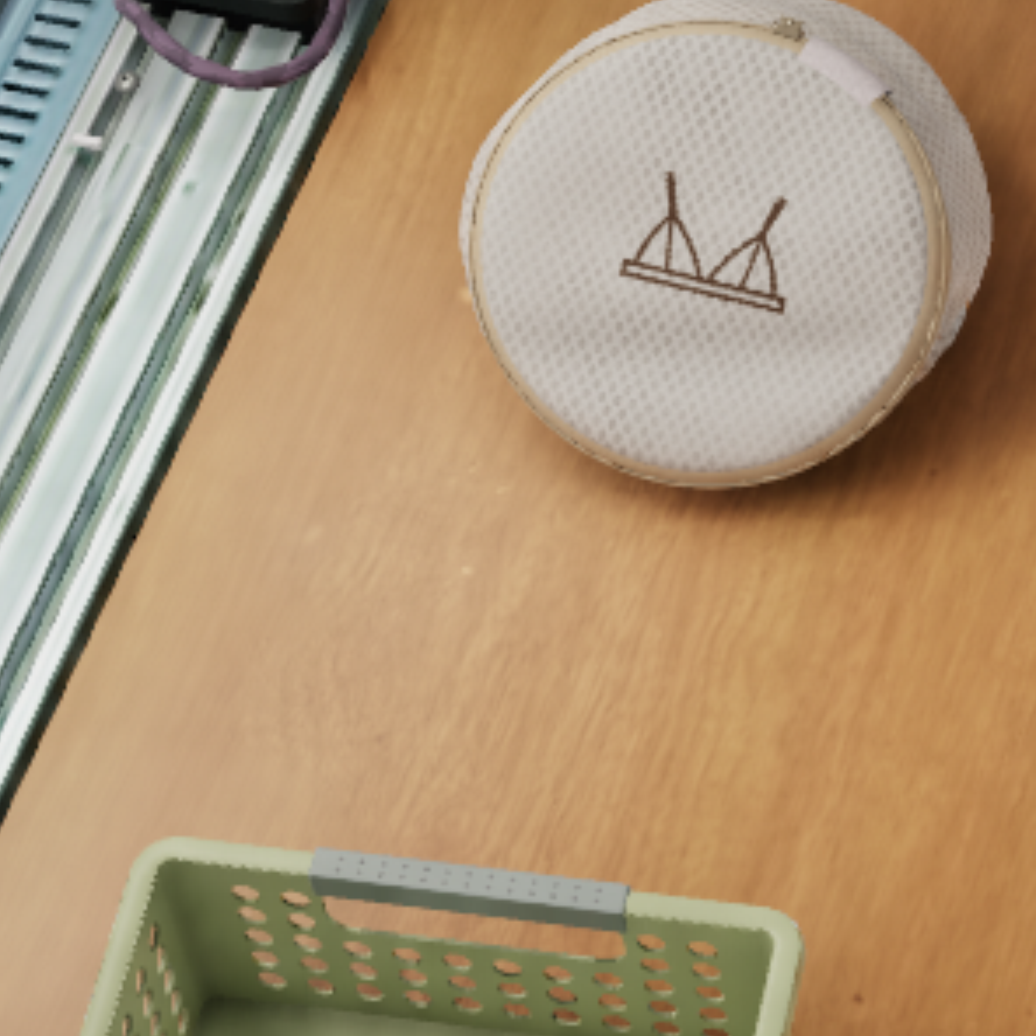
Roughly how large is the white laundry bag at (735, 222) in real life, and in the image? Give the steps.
Real span: about 18.2 cm
Edges: (539, 419), (913, 45)
Span in the image = sqrt((913 - 539)^2 + (419 - 45)^2) = 529 px
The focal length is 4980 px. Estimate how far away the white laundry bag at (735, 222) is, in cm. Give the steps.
Depth = focal length * real span / span in the image = 4980 * 18.2 / 529 = 171.3 cm
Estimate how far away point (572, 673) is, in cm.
163.1
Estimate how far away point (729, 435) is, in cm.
163.9
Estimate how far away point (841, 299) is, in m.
1.629
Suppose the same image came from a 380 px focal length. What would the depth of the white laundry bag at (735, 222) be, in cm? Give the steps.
Depth = focal length * real span / span in the image = 380 * 18.2 / 529 = 13.1 cm
